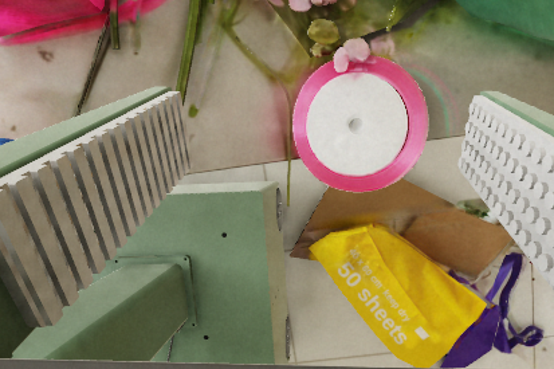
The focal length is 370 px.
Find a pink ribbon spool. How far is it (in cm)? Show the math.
Location: (380, 130)
Edges: (292, 123), (427, 123)
Size in pixels = 427 − 292 = 135 px
Real size ≈ 7.9 cm
Distance = focal length × real size / size in pixels = 370 × 7.9 / 135 = 21.7 cm
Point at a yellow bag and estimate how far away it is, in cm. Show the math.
Location: (378, 283)
Edges: (362, 317), (419, 253)
Size in pixels = √((419 − 362)² + (317 − 253)²) = 86 px
Real size ≈ 25.6 cm
Distance = focal length × real size / size in pixels = 370 × 25.6 / 86 = 110.1 cm
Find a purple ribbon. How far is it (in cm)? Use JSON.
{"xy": [467, 349], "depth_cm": 120.4}
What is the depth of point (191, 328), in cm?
90.4
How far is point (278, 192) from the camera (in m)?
1.074
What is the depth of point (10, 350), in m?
0.052
